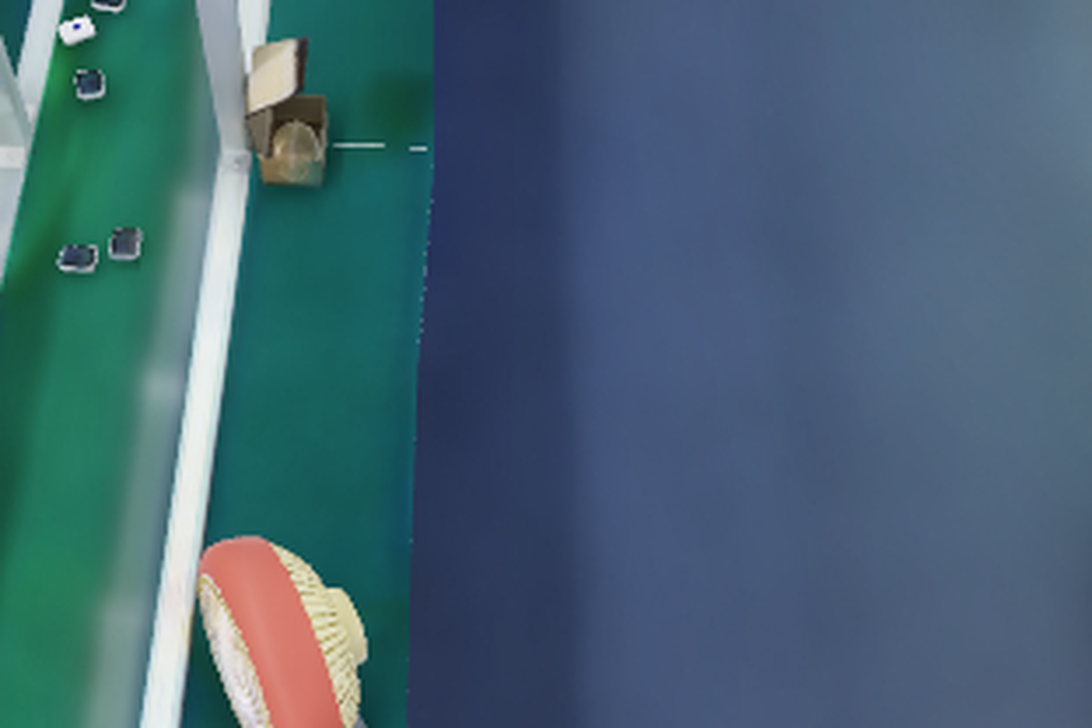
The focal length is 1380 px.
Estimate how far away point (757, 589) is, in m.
2.371
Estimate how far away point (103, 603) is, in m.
1.583
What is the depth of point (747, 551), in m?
2.406
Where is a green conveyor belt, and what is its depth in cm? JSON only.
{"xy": [89, 400], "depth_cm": 171.3}
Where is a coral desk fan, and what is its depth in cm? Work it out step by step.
Pixel: (271, 603)
Edges: (220, 677), (359, 622)
Size in the image = sqrt((359 - 220)**2 + (677 - 622)**2) = 149 px
Physical size ~ 14.9 cm
Distance = focal length * physical size / size in the image = 1380 * 14.9 / 149 = 138.0 cm
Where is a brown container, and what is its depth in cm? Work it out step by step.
Pixel: (299, 127)
Edges: (287, 42), (287, 185)
Size in the image = 185 - 42 = 143 px
Physical size ~ 18.5 cm
Distance = focal length * physical size / size in the image = 1380 * 18.5 / 143 = 178.5 cm
